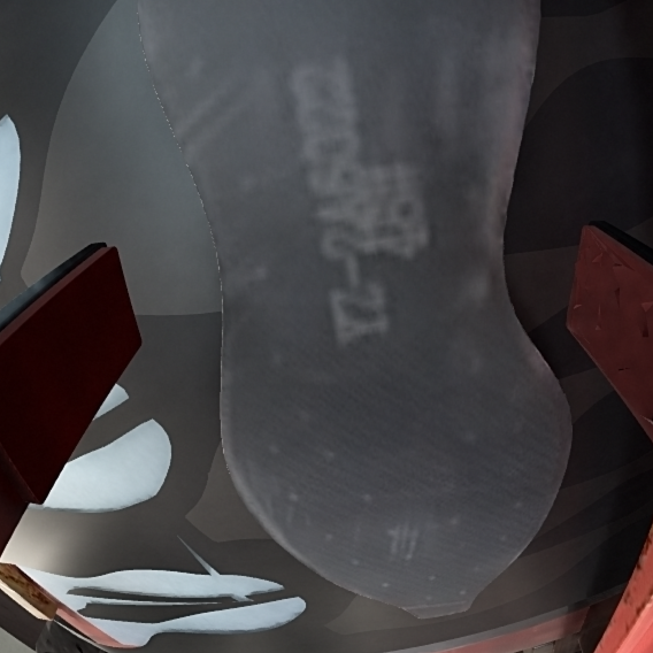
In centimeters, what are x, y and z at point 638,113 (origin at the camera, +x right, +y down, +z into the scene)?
(9.8, -6.7, 10.3)

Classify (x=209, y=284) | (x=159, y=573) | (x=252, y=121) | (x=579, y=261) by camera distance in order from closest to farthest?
1. (x=579, y=261)
2. (x=252, y=121)
3. (x=209, y=284)
4. (x=159, y=573)

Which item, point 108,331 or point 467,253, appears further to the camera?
point 467,253

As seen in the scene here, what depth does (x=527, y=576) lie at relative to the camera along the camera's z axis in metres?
0.226

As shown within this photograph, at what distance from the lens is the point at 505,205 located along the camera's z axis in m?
0.100

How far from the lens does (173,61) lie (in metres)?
0.085

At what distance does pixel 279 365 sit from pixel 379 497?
6.6 cm

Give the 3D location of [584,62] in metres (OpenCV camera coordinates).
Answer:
(0.075, -0.078, 0.098)

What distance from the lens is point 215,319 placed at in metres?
0.140

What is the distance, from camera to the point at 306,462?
5.58 inches

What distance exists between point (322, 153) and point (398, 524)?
13.6cm

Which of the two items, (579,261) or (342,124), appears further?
(342,124)

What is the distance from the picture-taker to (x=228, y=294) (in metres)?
0.113

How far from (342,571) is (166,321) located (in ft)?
0.431

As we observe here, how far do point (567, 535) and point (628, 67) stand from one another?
23.1 cm

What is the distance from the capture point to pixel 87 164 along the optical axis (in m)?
0.117

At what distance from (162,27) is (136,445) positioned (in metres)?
0.158

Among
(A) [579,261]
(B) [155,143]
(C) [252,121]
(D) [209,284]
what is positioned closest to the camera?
(A) [579,261]

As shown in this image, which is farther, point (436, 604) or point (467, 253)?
point (436, 604)

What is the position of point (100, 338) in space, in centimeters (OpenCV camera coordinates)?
(-3.9, 0.2, 6.9)

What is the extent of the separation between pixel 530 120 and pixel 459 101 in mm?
36

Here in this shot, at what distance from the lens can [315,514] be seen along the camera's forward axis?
6.13 inches

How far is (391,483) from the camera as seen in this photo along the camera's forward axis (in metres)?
0.147
